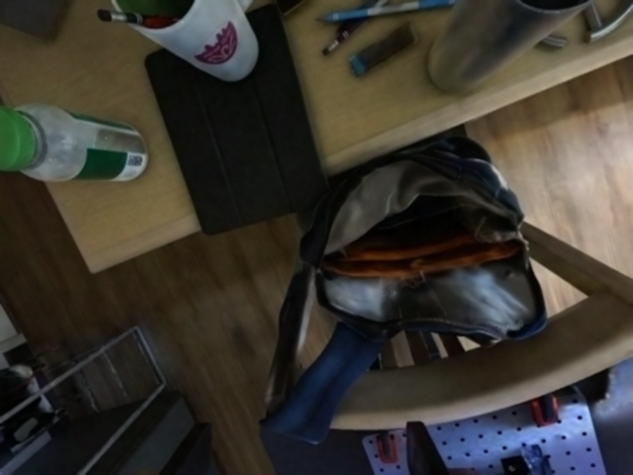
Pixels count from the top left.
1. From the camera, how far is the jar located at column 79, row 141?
0.317 metres.
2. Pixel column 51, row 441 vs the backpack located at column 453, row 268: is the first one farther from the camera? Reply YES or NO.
YES.
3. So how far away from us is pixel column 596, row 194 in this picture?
1.051 metres.
